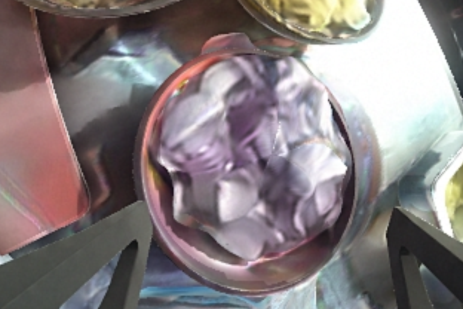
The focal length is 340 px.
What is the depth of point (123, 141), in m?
0.214
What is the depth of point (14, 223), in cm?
15.3
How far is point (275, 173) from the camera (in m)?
0.226
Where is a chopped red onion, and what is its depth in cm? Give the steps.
Pixel: (253, 174)
Endpoints: (228, 59), (283, 252)
Size in the image = √((283 − 228)² + (252 − 59)²) = 201 px
True size ≈ 14.0 cm
Distance from the camera = focal length × true size ÷ size in the image = 340 × 14.0 ÷ 201 = 23.7 cm
